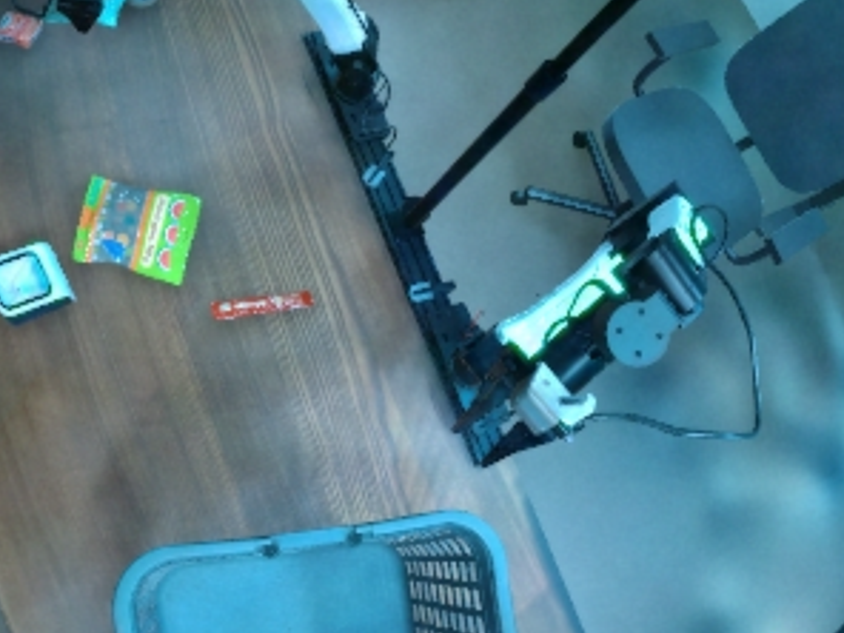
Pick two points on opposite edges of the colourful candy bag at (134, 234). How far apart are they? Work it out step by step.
Real span: about 11.5 cm
Opposite edges: (127, 267), (145, 191)
Span in the image = sqrt((145 - 127)^2 + (267 - 191)^2) = 78 px
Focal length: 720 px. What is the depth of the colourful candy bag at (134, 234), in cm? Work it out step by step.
Distance = focal length * real span / span in the image = 720 * 11.5 / 78 = 106.2 cm
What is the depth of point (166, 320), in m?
1.015
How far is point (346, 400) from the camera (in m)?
1.077
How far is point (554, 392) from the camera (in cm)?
61.1
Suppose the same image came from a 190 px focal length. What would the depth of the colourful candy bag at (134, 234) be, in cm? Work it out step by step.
Distance = focal length * real span / span in the image = 190 * 11.5 / 78 = 28.0 cm
